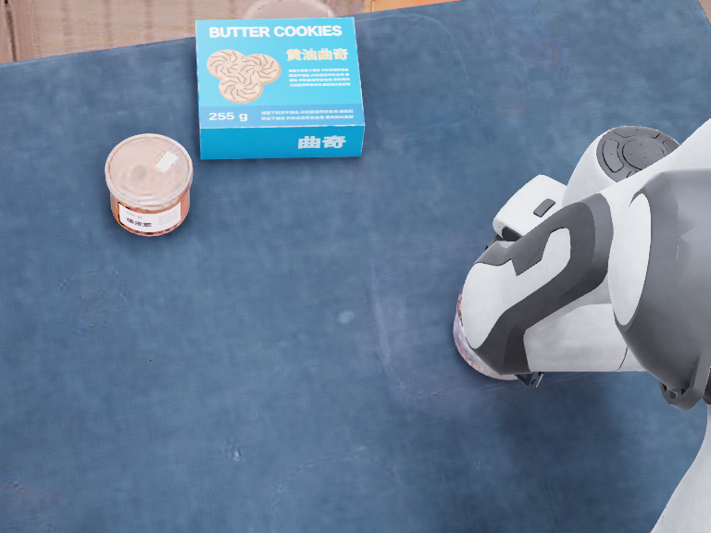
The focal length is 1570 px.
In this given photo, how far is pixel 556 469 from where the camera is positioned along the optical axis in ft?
4.695

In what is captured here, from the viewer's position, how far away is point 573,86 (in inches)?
65.34

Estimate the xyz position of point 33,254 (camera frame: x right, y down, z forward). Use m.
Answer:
(-0.307, -0.011, 1.496)

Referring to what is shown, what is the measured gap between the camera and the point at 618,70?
65.99 inches

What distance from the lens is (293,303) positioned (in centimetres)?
149.4

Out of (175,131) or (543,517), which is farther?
(175,131)

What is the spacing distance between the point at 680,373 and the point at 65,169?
0.911 meters

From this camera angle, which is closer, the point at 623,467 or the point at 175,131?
the point at 623,467

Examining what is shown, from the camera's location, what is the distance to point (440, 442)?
1434 millimetres

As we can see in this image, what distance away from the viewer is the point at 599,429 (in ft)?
4.776

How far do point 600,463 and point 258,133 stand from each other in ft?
1.497

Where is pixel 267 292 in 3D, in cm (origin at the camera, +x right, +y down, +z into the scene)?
(-8.4, 2.5, 149.8)

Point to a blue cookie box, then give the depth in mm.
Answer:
(286, 66), 1571 mm

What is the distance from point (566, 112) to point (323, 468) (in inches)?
18.99

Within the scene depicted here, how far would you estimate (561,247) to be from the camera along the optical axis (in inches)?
40.18

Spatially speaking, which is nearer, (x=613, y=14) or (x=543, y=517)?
(x=543, y=517)

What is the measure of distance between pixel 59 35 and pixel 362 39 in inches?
31.73

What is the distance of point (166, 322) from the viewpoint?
1.472 metres
